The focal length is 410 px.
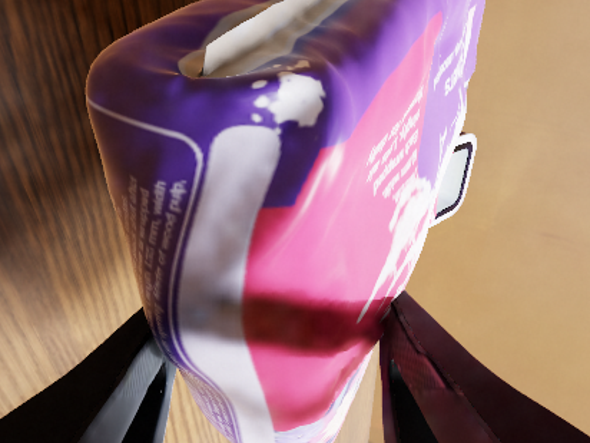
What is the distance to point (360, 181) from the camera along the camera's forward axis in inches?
2.33

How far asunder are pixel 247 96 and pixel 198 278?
0.025 m

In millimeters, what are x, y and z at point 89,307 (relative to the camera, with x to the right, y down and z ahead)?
(-77, 30, 157)

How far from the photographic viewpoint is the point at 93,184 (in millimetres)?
139

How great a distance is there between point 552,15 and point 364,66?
0.440 meters

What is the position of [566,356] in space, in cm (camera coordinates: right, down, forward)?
(36.4, 17.3, 60.3)

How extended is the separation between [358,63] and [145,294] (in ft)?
0.150

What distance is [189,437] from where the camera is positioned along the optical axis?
25.9 cm

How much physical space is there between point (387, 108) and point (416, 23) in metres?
0.019

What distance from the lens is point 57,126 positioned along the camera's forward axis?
121 millimetres

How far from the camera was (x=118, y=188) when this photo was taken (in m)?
0.060

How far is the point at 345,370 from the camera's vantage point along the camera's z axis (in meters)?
0.095

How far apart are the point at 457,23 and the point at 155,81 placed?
0.249 ft

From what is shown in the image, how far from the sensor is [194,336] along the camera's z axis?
0.207ft

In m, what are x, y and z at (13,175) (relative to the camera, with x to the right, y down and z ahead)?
(-0.081, -0.014, 0.115)

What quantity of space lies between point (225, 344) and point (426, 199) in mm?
53

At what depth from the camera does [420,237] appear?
3.81 inches

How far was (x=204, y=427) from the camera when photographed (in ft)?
0.891
